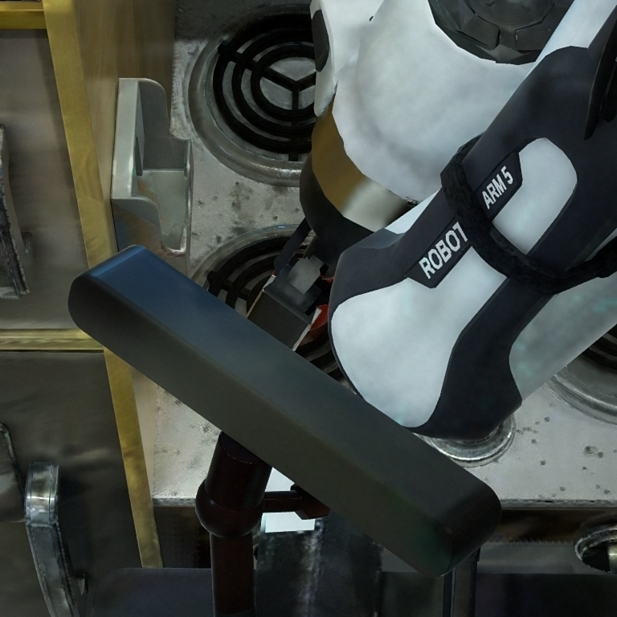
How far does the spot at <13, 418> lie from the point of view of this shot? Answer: 118.7 centimetres.
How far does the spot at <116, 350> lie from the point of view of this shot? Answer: 82.3 centimetres.
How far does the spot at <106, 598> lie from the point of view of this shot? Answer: 108.5 centimetres.
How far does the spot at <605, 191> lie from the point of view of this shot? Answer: 80.2 centimetres.
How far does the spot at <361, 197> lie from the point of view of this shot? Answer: 106.3 centimetres.
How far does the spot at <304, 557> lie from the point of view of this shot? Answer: 108.5 centimetres.
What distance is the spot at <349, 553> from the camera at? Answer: 108.9 centimetres.
